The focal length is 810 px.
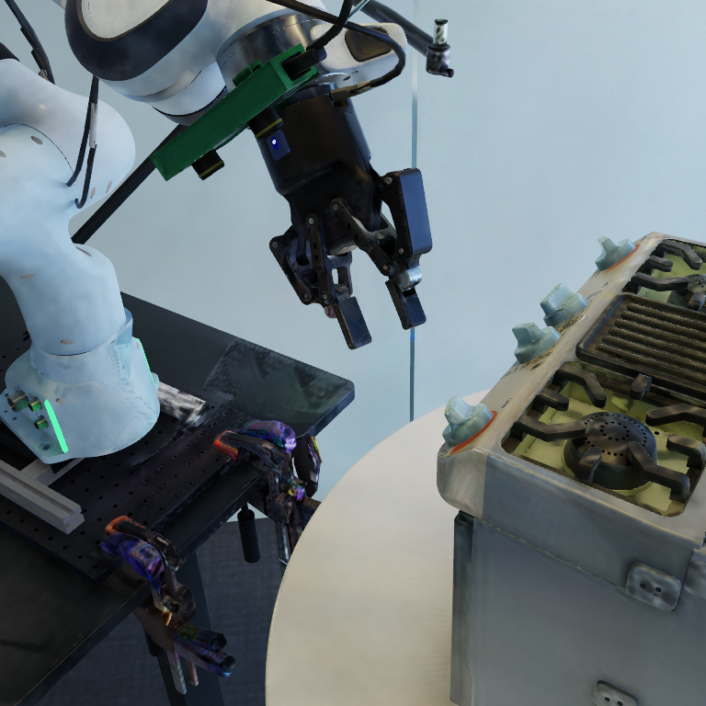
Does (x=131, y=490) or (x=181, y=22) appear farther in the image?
(x=131, y=490)

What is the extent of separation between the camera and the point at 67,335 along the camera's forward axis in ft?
2.936

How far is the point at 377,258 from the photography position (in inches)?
22.08

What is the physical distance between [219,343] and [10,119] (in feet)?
1.690

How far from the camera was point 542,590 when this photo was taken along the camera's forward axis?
0.585 metres

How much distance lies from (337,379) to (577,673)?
0.637 meters

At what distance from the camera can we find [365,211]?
56.2cm

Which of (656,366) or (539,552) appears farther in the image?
(656,366)

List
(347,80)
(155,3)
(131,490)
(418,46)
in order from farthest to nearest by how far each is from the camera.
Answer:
(418,46) → (131,490) → (347,80) → (155,3)

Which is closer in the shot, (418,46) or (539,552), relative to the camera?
(539,552)

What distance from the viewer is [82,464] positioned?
3.377 feet

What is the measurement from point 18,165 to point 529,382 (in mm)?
520

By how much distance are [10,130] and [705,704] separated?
781 mm

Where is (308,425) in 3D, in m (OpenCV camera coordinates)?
(-0.061, 0.099, 1.100)

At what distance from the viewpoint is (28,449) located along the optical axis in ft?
3.282

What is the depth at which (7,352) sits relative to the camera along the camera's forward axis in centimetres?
123.9

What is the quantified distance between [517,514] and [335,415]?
0.597 meters

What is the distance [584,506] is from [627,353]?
0.516 ft

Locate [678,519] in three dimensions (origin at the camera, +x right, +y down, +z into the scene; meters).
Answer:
(0.201, 0.103, 0.496)

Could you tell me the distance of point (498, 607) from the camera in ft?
2.060

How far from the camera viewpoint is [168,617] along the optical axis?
2.961ft

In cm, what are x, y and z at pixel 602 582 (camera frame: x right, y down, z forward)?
(16.8, 15.4, 54.2)

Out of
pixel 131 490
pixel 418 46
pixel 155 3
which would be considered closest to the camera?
pixel 155 3
